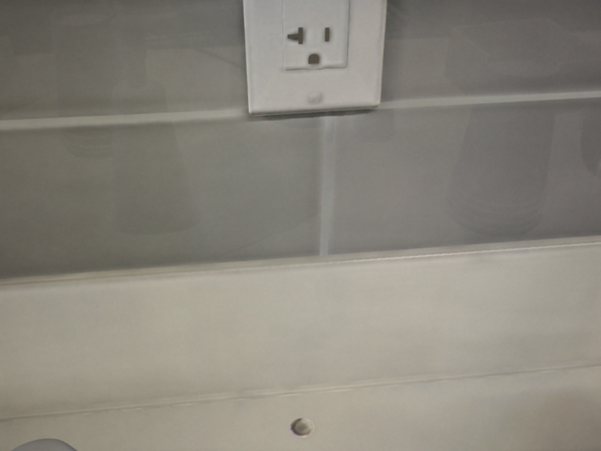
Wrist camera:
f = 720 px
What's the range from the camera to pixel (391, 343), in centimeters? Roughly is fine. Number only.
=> 48
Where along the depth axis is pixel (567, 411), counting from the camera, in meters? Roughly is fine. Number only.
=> 0.48
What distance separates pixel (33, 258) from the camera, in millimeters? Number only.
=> 415
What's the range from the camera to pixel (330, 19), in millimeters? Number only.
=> 343
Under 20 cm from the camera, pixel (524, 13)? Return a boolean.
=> False
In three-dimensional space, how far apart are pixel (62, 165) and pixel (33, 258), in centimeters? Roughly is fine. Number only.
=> 7
